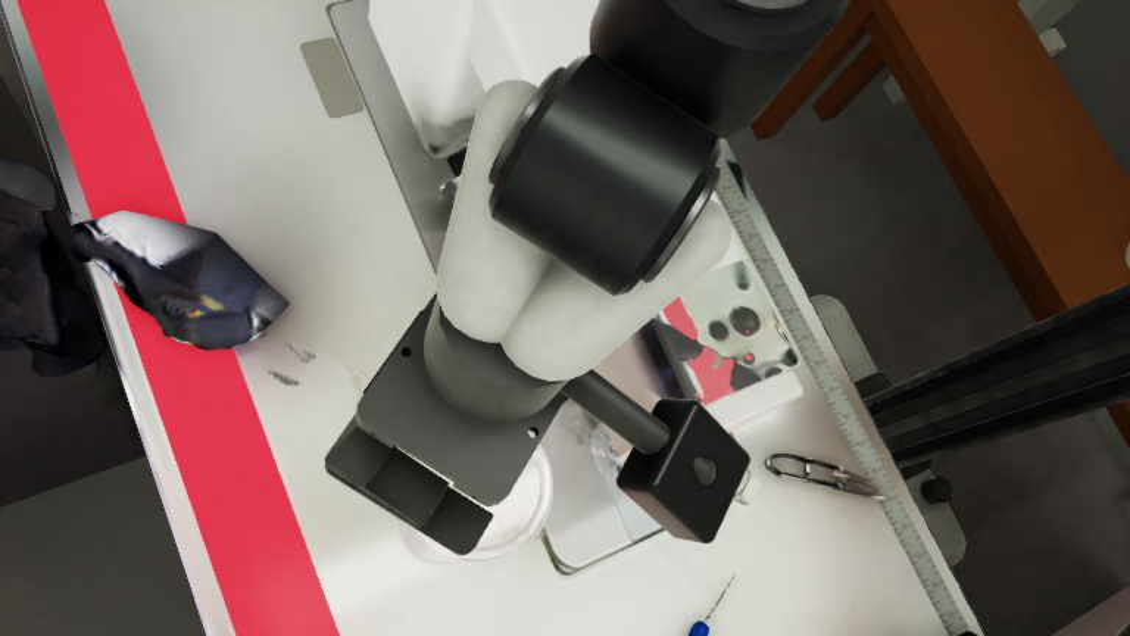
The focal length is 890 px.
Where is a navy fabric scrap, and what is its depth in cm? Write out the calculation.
Location: (221, 296)
Opposite edges: (110, 214), (253, 338)
Span in pixels = sqrt((253 - 110)^2 + (338 - 214)^2) = 189 px
Actual span: about 14.1 cm
Depth = focal length * actual span / span in pixels = 890 * 14.1 / 189 = 66.4 cm
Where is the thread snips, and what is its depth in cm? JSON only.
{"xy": [805, 477], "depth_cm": 72.7}
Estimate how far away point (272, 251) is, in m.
0.69
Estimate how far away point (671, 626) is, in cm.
66.8
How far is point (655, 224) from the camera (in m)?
0.24
